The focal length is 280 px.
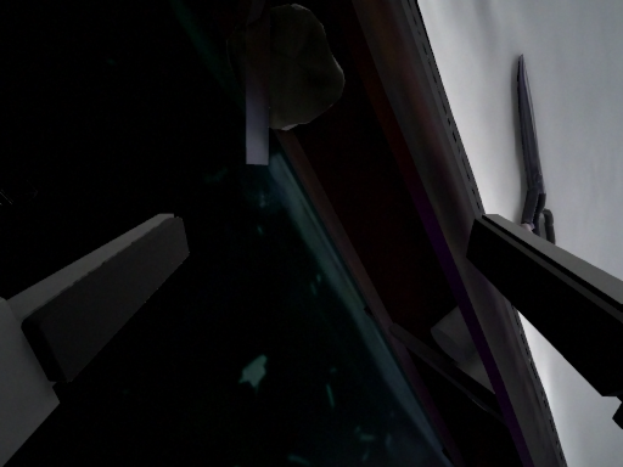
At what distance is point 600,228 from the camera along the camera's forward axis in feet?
1.595

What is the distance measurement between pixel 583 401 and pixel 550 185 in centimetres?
46.2

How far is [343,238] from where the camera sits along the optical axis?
3.472 feet

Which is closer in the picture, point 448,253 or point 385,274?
point 448,253

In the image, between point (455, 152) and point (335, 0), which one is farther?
point (455, 152)

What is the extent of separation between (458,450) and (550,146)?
5.651 feet

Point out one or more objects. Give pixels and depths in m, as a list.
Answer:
- long flat strip (254, 50): 0.734 m
- dark rounded flat slab (304, 43): 0.786 m

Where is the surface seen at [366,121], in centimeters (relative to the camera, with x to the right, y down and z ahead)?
(19.8, -40.3, 101.6)

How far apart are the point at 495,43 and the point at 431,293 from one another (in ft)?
3.542

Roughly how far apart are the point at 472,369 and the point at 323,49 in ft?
4.398

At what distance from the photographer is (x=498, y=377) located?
47.8cm

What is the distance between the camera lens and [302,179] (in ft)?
3.228

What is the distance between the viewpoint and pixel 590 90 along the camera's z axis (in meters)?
0.421

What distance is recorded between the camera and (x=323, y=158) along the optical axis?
3.218 feet

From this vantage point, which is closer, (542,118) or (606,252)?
(542,118)

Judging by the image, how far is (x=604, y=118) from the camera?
442mm

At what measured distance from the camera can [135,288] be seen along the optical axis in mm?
61

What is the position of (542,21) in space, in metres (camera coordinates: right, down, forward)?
(0.297, -0.274, 0.366)
